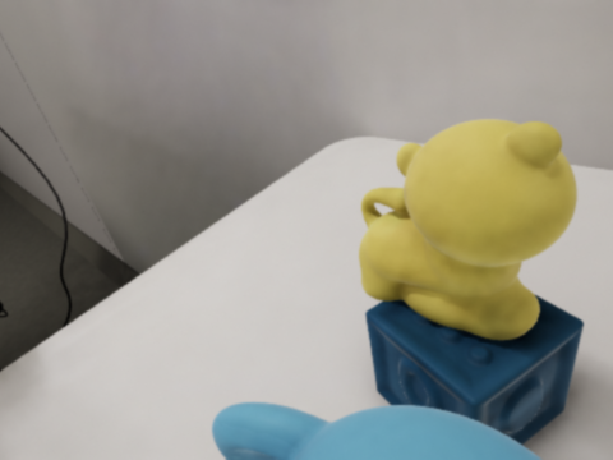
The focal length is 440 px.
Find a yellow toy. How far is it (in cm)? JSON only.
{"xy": [484, 237], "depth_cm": 11.8}
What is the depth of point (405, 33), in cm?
36.1
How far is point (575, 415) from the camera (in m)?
0.180
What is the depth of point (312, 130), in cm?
50.6
